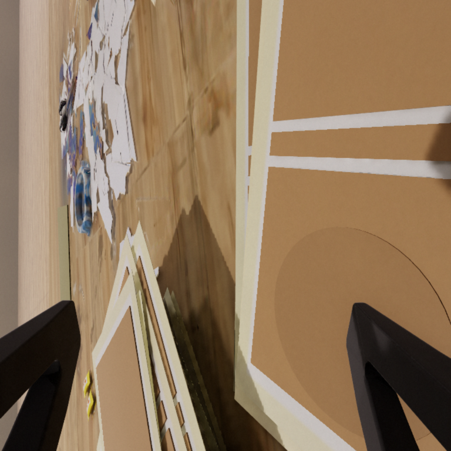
**Before approaching point (150, 354), how far must I move horizontally and vertically to be lined up?**
left: 1.7in / down: 5.2in

**Before approaching point (444, 160), how far must I move horizontally and vertically to be lined up?**
right: 2.7in / up: 1.1in

**Before approaching point (303, 29), how far must I move horizontally and vertically to be lined up?**
right: 1.5in / up: 2.1in

**Please report the distance between the lens and point (303, 29).**
7.9in

